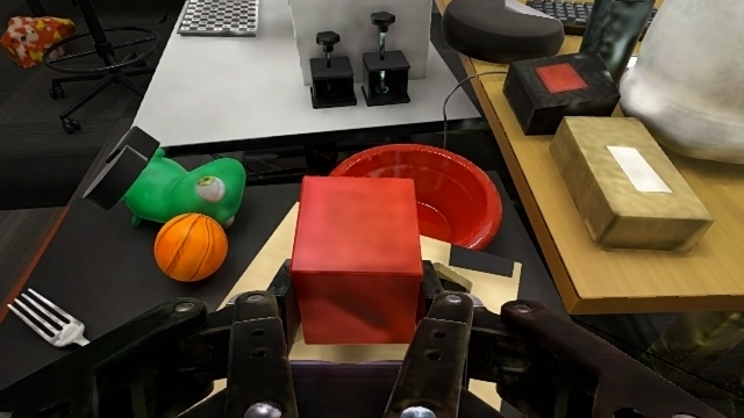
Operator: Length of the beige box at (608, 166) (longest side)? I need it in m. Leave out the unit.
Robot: 0.176
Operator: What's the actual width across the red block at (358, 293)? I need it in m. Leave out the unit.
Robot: 0.045
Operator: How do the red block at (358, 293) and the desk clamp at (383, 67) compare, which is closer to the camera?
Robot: red block
